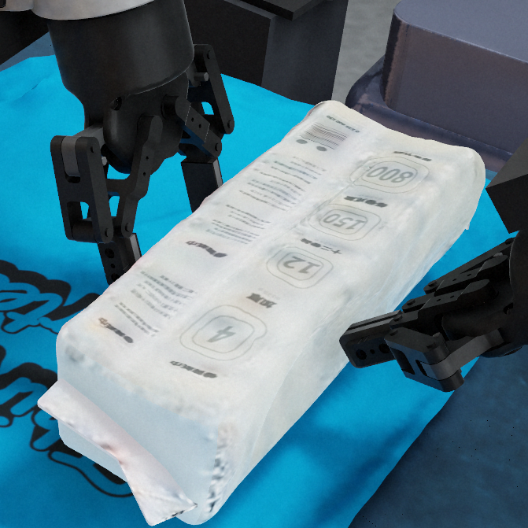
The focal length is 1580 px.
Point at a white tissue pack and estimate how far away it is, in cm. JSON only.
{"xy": [225, 274], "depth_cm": 85.2}
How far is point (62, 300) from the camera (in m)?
0.997
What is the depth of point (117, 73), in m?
0.836
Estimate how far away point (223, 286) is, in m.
0.847
